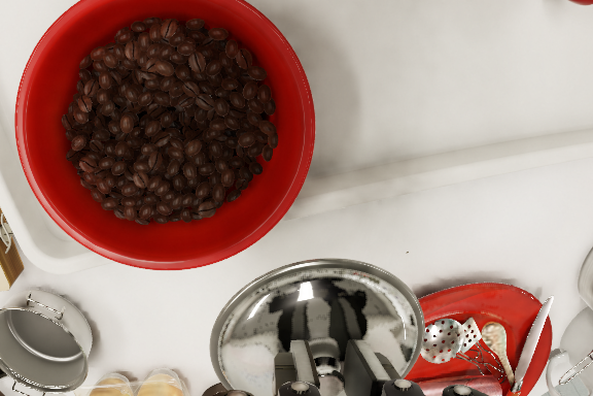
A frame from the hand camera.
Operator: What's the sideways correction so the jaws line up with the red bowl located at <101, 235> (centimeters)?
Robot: 12.0 centimeters left
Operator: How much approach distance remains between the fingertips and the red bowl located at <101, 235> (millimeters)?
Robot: 87 millimeters
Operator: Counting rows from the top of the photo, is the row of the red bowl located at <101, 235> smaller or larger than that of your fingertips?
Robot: smaller
